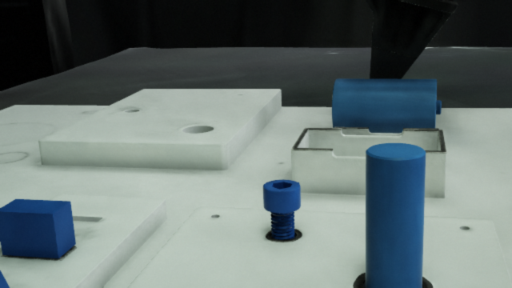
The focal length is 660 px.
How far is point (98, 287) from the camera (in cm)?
21.2
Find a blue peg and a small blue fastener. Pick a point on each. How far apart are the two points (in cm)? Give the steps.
Blue peg: pixel (390, 198), depth ≈ 17.4 cm
Small blue fastener: pixel (277, 198), depth ≈ 21.7 cm
Difference across the image ≈ 2.9 cm
Depth difference = 21.7 - 17.4 = 4.3 cm
Distance = sqrt(difference across the image^2 + depth difference^2) = sqrt(2.9^2 + 4.3^2) = 5.2 cm
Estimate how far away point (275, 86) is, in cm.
59.1
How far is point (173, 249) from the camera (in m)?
0.220
